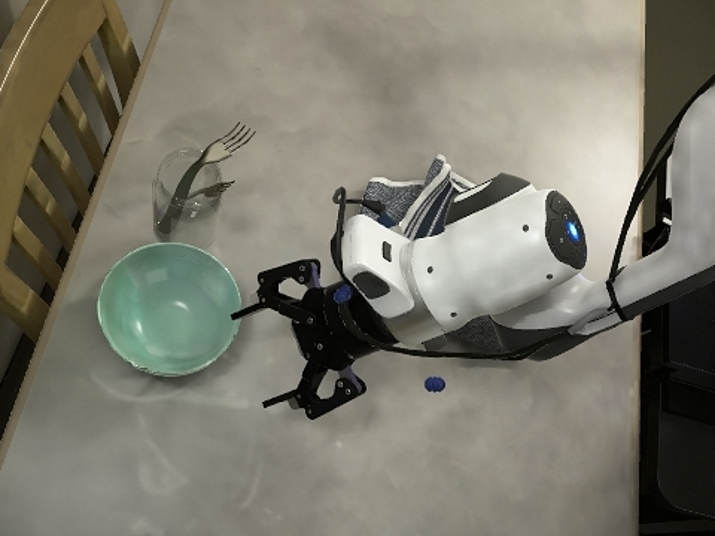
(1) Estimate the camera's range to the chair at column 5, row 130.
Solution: 773 millimeters
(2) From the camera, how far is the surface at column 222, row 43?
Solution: 1007 millimeters
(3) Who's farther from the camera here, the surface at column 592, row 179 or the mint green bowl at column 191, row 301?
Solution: the surface at column 592, row 179
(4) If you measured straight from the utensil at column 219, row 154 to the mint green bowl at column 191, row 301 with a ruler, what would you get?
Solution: 185 millimeters
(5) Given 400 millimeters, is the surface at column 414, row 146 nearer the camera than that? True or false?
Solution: false
